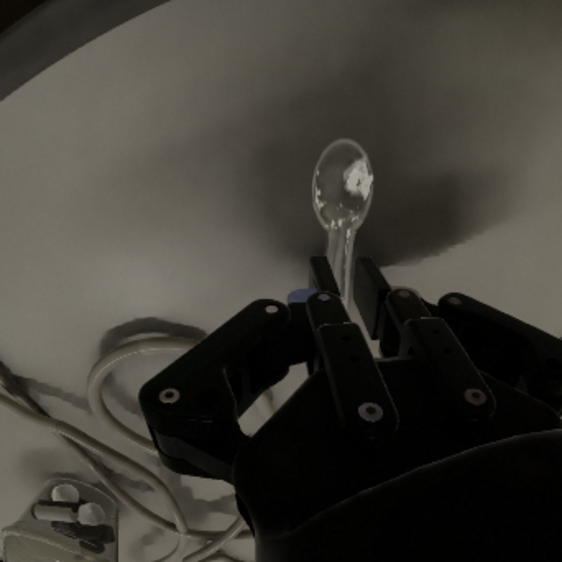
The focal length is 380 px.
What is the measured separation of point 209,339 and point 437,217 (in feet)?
0.398

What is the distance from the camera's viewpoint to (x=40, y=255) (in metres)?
0.162

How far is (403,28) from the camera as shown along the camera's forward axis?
0.127 m

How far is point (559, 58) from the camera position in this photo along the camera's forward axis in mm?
130

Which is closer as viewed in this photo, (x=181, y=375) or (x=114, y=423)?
(x=181, y=375)

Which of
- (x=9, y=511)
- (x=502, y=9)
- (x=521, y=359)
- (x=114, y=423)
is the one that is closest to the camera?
(x=521, y=359)

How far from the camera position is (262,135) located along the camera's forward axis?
14.5cm

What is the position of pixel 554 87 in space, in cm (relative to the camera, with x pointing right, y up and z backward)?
(14.0, 9.4, -13.7)

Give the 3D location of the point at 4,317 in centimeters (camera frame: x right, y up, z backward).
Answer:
(-16.1, -2.4, -17.8)

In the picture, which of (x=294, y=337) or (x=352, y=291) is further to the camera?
(x=352, y=291)

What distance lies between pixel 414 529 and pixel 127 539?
392 millimetres

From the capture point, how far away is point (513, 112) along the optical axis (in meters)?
0.143

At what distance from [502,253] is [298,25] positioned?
15.0 cm

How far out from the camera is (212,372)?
0.092 m

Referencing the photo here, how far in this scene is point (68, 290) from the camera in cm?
17.2

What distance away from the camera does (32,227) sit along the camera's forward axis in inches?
6.13

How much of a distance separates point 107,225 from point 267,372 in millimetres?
99
